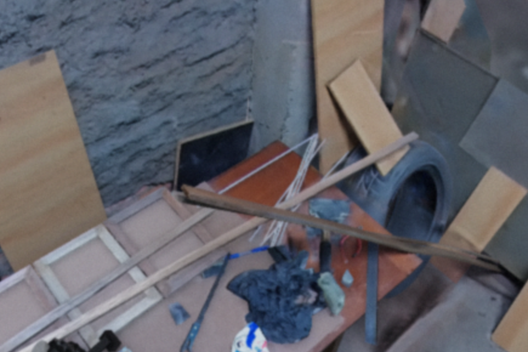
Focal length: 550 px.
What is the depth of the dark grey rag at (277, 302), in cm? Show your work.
Actual span ≈ 28.1 cm
Edges: (245, 321), (334, 269)
Span in pixels = √((334 - 245)² + (321 - 269)²) = 103 px
Distance from the camera = focal length · actual span / span in pixels = 550 · 28.1 / 103 = 150.0 cm
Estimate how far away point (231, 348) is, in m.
1.337
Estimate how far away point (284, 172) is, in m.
1.765
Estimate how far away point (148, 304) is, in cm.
139.2
